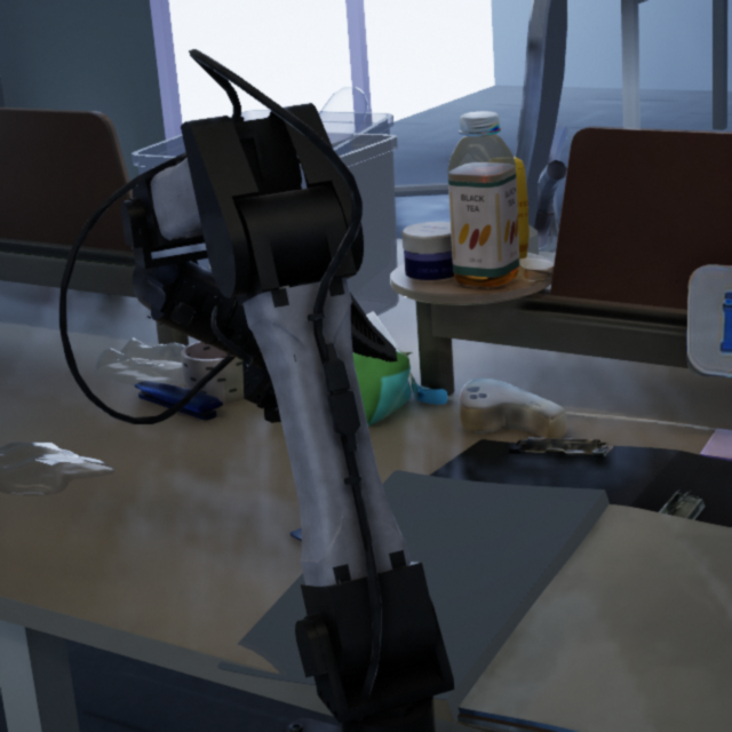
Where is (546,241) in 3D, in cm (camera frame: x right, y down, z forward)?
(32.4, -22.3, 276.1)

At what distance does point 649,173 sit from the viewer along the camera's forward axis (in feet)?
5.060

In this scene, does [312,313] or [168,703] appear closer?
[312,313]

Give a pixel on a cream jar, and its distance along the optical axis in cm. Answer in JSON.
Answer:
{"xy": [418, 262], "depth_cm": 166.8}

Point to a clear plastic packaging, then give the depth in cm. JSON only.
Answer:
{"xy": [45, 477], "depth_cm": 158.1}

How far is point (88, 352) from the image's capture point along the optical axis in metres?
2.010

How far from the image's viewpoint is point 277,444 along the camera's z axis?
165.9cm

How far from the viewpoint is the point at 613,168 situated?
1.562 meters

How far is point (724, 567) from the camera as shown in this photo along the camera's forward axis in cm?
123.6

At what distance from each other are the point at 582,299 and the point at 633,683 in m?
0.596

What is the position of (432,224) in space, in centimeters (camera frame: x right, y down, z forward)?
(7.4, -15.7, 170.1)

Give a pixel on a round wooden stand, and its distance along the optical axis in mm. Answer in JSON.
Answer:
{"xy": [514, 289], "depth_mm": 1621}

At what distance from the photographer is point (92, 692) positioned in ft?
8.690

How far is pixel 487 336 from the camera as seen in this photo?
1.693 metres

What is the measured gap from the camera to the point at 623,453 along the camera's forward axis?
1.526m

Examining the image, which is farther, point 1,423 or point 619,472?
point 1,423

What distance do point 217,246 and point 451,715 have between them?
15.34 inches

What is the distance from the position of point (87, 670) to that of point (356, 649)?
184.1cm

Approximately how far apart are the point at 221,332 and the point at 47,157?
2.700ft

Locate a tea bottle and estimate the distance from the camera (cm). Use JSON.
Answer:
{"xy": [480, 230], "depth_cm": 160.4}
